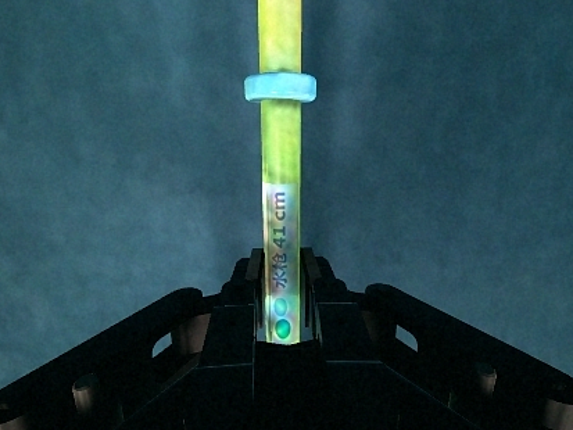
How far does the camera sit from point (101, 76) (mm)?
I'd say 185 mm.
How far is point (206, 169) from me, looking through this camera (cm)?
The depth is 20.0 cm.
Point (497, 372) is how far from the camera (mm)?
That's 72 mm.
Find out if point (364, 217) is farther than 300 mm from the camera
no
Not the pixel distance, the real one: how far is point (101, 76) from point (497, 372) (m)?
Roughly 0.232 m.
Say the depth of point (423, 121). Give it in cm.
19.6 cm or so.
